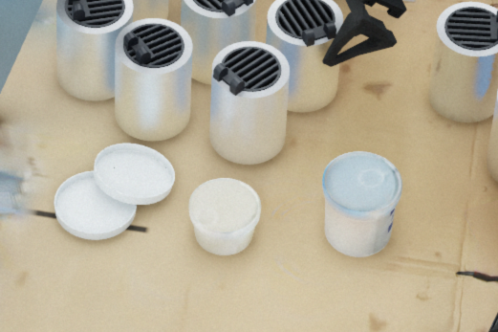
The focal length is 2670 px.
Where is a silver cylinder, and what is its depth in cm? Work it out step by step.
Pixel: (158, 46)
Opposite edges: (153, 18), (153, 140)
Size in the image = 140 - 18 = 122 px
Real size ≈ 13.5 cm
Distance from the camera = focal length × real size / size in the image = 2670 × 13.5 / 122 = 295.5 cm
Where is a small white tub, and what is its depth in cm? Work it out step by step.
Pixel: (225, 208)
Opposite edges: (224, 178), (224, 255)
Size in the image = 255 - 178 = 77 px
Real size ≈ 8.2 cm
Distance from the camera = focal length × real size / size in the image = 2670 × 8.2 / 77 = 284.3 cm
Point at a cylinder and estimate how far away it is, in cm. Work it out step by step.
Pixel: (458, 41)
Opposite edges: (459, 121), (478, 1)
Size in the image = √((478 - 459)² + (121 - 1)²) = 121 px
Real size ≈ 13.6 cm
Distance from the camera = focal length × real size / size in the image = 2670 × 13.6 / 121 = 300.1 cm
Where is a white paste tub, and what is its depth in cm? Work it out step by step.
Pixel: (357, 220)
Opposite edges: (362, 151), (362, 257)
Size in the image = 257 - 151 = 106 px
Real size ≈ 11.2 cm
Distance from the camera = focal length × real size / size in the image = 2670 × 11.2 / 106 = 282.1 cm
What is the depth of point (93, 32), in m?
2.89
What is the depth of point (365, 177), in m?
2.82
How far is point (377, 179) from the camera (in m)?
2.82
